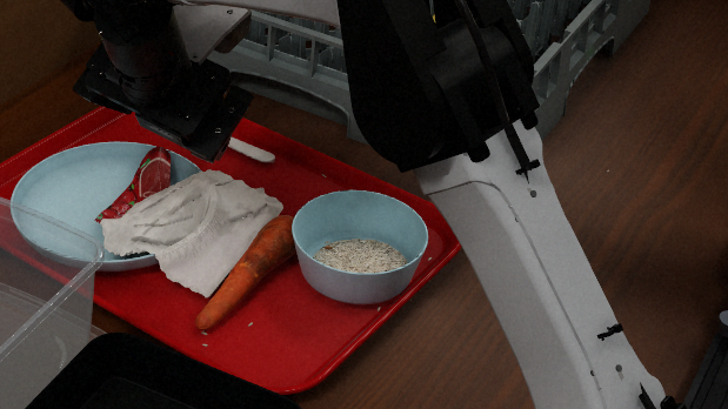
Prompt: open gripper how much for the light blue bowl @ (387, 210) (centimetres)? A rough figure will do. Format: JSON
Response: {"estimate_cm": 12}

Prompt: Distance between the white crumpled napkin @ (188, 253) and the light blue bowl @ (387, 210) please
Give it in centimetres. A rough figure will do. Format: JSON
Response: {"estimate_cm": 18}

Prompt: Camera-to-white crumpled napkin @ (188, 253) range (centimetres)? A rough figure will do. Format: JSON
Response: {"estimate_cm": 109}

Prompt: Give me the range from the camera to the orange carrot @ (273, 241). Give it in centimetres. A rough figure will do. Format: JSON
Response: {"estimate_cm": 109}

